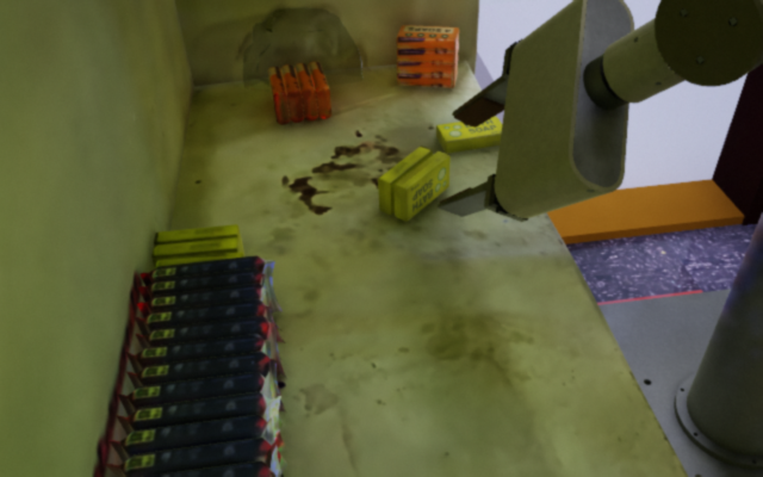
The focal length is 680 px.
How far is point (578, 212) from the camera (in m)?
2.13
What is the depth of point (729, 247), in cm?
202.9
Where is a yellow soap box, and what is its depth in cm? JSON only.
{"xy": [386, 206], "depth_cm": 63.1}
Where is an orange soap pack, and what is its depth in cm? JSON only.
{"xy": [416, 67], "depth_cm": 81.0}
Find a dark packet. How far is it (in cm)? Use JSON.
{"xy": [221, 347], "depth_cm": 44.4}
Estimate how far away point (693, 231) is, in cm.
208.9
